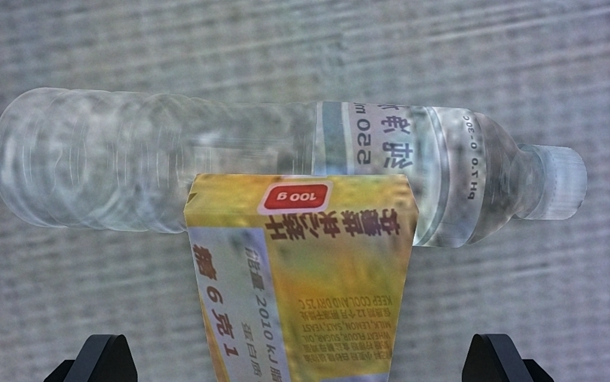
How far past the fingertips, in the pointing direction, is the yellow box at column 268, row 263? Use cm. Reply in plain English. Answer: 2.8 centimeters more.
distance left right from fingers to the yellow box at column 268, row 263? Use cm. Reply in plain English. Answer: Close to 1.0 centimeters to the left.
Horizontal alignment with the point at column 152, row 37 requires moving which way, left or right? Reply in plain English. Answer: From what I can see, left.
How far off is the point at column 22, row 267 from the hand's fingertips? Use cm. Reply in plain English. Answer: Around 16.9 centimeters, I'd say.
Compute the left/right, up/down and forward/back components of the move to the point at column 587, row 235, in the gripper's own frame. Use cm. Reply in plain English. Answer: You'd move 14.1 centimeters to the right, 3.4 centimeters down and 9.0 centimeters forward.
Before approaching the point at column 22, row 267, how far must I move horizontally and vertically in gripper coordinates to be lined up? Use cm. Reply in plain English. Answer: Aligning the claw with the point at column 22, row 267 in the tool frame takes 13.9 centimeters to the left and 4.9 centimeters down.
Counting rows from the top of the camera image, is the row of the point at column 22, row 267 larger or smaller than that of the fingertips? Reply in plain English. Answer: The row number is smaller for the point at column 22, row 267.
